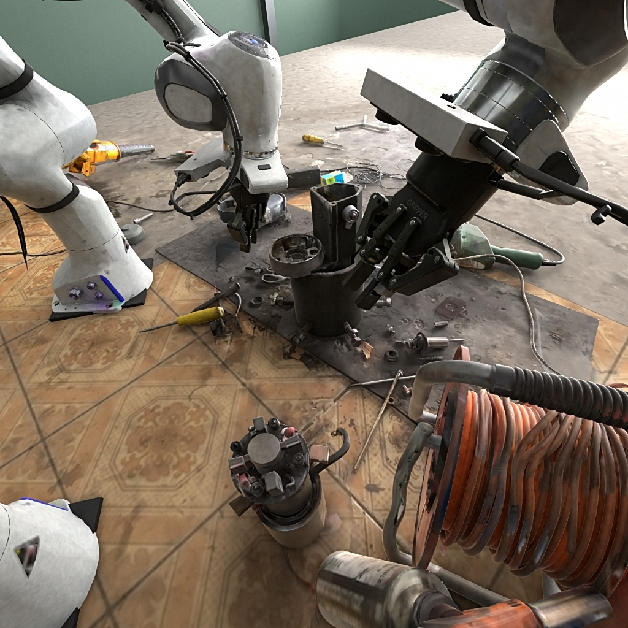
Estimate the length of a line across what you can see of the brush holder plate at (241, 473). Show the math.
True span: about 7.8 cm
Edges: (241, 494), (296, 430)
Apparent span = sqrt((296 - 241)^2 + (494 - 430)^2) = 84 px
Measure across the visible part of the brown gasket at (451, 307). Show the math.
True span: about 4.6 cm
Edges: (440, 302), (461, 313)
Apparent span = sqrt((461 - 440)^2 + (313 - 302)^2) = 24 px
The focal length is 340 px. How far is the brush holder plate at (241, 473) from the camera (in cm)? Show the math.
Depth = focal length * true span / apparent span = 340 * 7.8 / 84 = 31.6 cm
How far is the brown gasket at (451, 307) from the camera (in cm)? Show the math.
Depth = focal length * true span / apparent span = 340 * 4.6 / 24 = 65.2 cm
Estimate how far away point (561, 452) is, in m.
0.282
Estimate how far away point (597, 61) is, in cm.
22.0
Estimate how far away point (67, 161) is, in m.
0.620
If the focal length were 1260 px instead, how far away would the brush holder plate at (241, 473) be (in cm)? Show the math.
Depth = focal length * true span / apparent span = 1260 * 7.8 / 84 = 117.0 cm
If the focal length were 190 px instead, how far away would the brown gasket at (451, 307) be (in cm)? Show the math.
Depth = focal length * true span / apparent span = 190 * 4.6 / 24 = 36.4 cm
